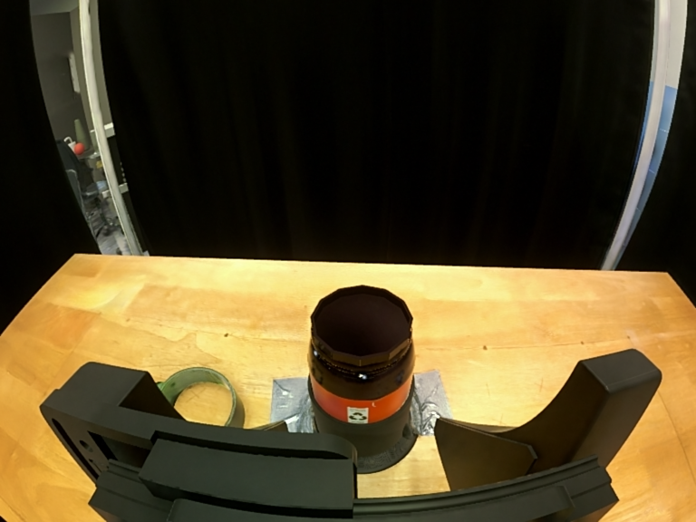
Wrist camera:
**Depth of the wide open ring at <206, 374> from the viewer? Measure in inches. Round it. Reply in plain English.**
It's 11 inches away.

**Depth of the surface at <462, 166> from the viewer? Measure in inches. Round it. Reply in plain English.**
It's 24 inches away.

**Depth of the jar at <353, 339> from the viewer? Measure in inches. Round it. Reply in plain English.**
It's 7 inches away.

